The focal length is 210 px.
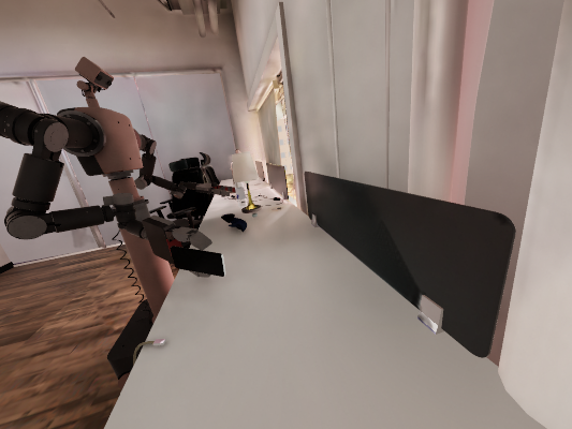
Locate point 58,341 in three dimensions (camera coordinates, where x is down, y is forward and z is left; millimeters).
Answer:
(935, 1524, 1668)

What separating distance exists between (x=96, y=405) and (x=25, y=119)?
4.477 ft

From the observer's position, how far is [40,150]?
585mm

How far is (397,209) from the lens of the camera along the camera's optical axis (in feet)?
1.47

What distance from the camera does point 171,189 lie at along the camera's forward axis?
1.55 meters

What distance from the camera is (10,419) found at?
105.3 centimetres

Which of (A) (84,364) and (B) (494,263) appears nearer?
(B) (494,263)

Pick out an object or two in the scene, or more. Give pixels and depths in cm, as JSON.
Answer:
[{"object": "table lamp", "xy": [249, 171], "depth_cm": 128.2}, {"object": "divider panel", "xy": [435, 248], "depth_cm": 37.6}, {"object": "black phone", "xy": [211, 259], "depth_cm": 57.9}]

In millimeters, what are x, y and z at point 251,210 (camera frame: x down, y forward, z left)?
(-23, 1350, 219)

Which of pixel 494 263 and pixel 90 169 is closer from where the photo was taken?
pixel 494 263

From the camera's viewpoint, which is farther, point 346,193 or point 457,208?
point 346,193

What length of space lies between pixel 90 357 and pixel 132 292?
717 millimetres

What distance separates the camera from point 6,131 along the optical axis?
1.820 feet

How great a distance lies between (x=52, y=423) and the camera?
1016 mm

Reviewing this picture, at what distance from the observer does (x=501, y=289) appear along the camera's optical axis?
28.7 cm

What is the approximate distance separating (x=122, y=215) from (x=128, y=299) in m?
1.65

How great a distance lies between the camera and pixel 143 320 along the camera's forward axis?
125.4 centimetres

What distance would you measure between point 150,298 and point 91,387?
61.0 centimetres
